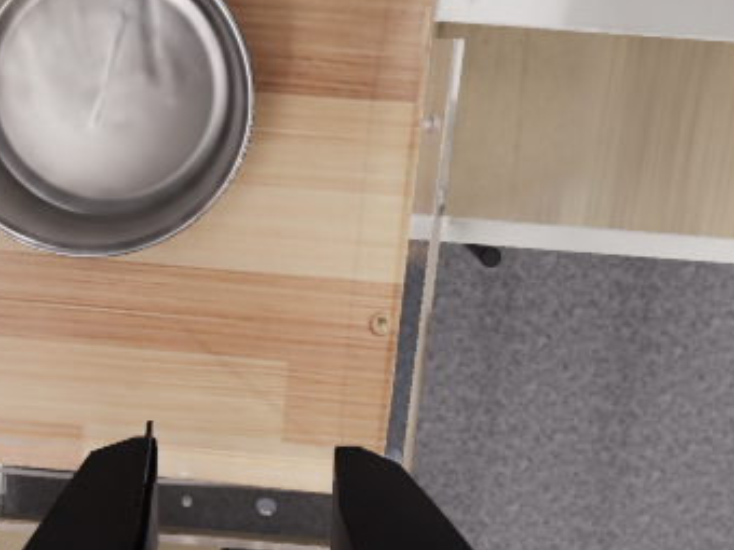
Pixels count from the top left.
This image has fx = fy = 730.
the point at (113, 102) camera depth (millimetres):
220
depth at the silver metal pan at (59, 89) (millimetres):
215
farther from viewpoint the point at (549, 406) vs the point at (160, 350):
point at (549, 406)
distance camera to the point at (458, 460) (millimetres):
996
